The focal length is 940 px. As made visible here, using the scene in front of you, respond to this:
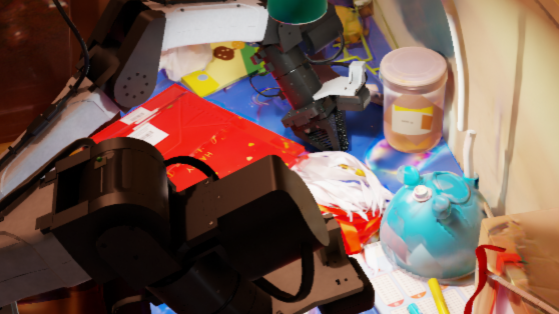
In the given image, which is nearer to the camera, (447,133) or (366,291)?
(366,291)

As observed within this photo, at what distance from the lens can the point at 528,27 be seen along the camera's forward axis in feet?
3.612

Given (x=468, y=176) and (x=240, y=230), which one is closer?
(x=240, y=230)

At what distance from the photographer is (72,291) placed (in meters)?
1.571

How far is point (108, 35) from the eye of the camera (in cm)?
123.7

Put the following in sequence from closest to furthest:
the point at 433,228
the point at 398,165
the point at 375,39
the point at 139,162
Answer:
the point at 139,162 → the point at 433,228 → the point at 398,165 → the point at 375,39

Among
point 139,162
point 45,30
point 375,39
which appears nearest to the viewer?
point 139,162

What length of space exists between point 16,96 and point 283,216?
59.71 inches

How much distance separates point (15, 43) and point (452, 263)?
1.326 m

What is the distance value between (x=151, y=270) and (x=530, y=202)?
0.712m

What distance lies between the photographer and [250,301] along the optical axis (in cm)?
67.4

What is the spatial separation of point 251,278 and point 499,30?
2.204ft

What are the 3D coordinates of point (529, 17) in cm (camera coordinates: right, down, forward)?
(29.0, -16.2, 109.3)

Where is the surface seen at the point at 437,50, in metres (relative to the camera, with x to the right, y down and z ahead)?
(0.242, -0.163, 1.442)

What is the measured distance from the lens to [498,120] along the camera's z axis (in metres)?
1.246

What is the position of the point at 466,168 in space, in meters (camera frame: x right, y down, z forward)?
(0.246, 0.015, 1.239)

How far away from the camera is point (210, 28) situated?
126.0 cm

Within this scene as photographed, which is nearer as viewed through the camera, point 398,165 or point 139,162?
point 139,162

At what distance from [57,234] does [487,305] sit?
2.117 ft

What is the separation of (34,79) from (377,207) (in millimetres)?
1014

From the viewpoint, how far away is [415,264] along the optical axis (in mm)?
1231

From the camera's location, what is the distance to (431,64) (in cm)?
138.2

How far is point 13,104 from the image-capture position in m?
1.989
